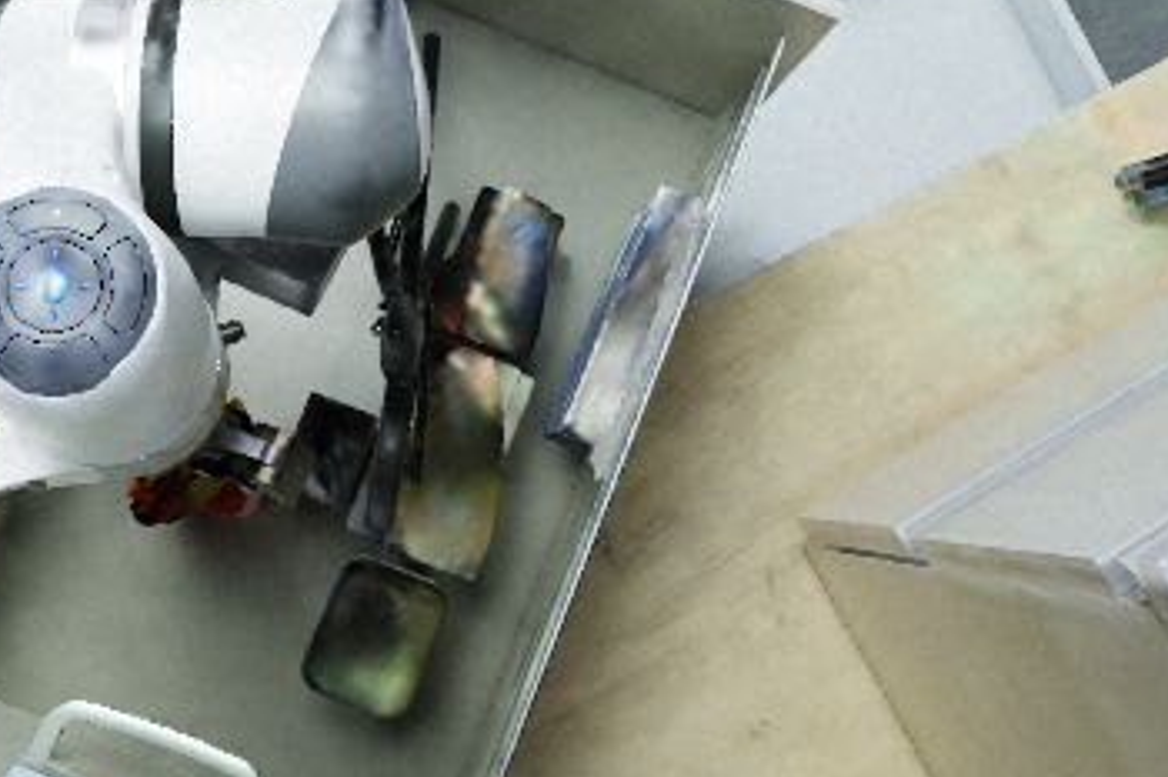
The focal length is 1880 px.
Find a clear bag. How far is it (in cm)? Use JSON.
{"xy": [645, 255], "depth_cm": 106.4}
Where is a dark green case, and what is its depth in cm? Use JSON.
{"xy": [372, 605], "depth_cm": 104.1}
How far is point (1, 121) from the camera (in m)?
0.68
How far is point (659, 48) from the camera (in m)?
1.14
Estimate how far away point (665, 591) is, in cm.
133.3
